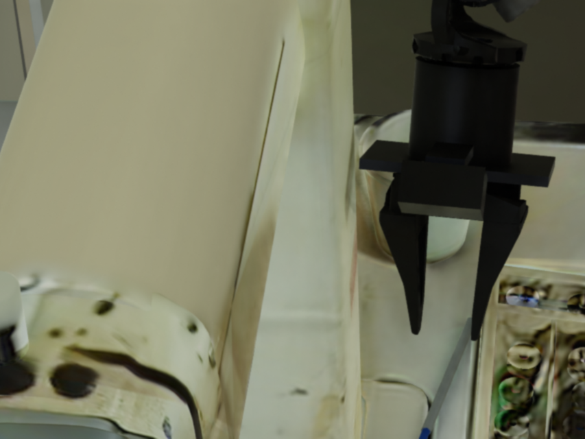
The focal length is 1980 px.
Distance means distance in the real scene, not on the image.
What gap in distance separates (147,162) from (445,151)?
41.2 cm

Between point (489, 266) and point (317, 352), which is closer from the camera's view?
point (317, 352)

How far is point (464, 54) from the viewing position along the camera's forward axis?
1.046m

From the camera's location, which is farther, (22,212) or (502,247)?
(502,247)

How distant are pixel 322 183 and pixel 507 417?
0.317 metres

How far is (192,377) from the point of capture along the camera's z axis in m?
0.585

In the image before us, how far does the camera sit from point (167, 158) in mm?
634

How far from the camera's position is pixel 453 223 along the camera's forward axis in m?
1.191

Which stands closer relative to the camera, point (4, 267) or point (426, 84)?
point (4, 267)

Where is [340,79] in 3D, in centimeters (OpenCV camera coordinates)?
(2.1, -6.2, 87.1)

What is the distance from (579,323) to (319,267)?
33.3 cm

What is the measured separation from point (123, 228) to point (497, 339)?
613 mm

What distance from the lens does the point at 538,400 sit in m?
1.148

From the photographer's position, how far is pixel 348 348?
0.964m

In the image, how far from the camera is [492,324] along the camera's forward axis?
1.176 m

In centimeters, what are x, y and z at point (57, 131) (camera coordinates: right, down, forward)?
(-7.6, -2.9, 63.9)

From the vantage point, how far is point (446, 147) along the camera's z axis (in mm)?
1032
